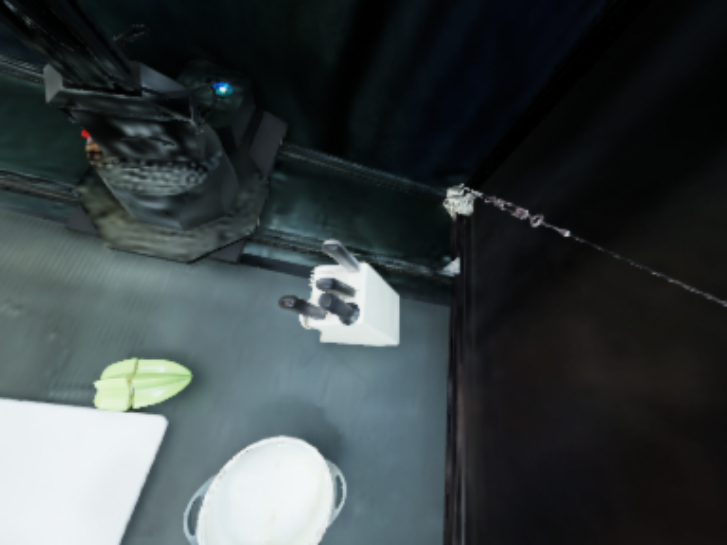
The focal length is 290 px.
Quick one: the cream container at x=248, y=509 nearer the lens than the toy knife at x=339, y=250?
no
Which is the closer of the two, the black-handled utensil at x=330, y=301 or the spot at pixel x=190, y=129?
black-handled utensil at x=330, y=301
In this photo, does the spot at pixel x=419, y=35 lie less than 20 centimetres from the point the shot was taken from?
no
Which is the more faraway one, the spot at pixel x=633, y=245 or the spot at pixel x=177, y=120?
spot at pixel x=177, y=120
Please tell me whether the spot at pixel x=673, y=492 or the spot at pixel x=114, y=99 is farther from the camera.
spot at pixel x=114, y=99
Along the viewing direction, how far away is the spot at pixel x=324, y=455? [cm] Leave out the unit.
37.6
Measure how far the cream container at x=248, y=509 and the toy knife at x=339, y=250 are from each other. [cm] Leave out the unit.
30.4
